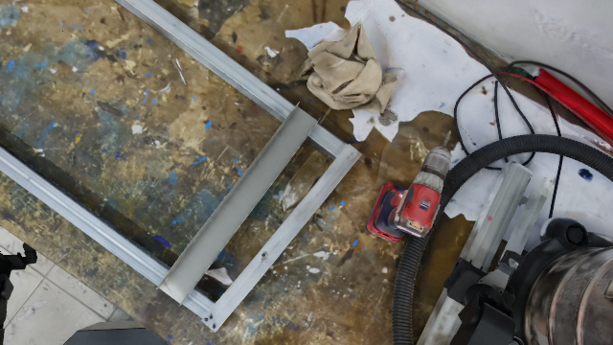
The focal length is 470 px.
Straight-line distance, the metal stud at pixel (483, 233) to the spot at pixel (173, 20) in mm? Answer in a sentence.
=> Between the metal stud at pixel (483, 233) and the spot at pixel (173, 20), the distance is 776 mm.
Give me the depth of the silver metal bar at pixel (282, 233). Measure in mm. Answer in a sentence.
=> The silver metal bar at pixel (282, 233) is at a depth of 919 mm.
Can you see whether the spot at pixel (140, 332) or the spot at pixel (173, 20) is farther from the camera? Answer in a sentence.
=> Between the spot at pixel (140, 332) and the spot at pixel (173, 20), the object deeper in the scene is the spot at pixel (140, 332).
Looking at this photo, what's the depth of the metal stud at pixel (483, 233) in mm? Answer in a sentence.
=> Measured from the camera, the metal stud at pixel (483, 233) is 948 mm away.
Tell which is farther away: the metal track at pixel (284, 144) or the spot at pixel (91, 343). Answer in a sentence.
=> As for the metal track at pixel (284, 144) and the spot at pixel (91, 343), the farther away is the spot at pixel (91, 343).
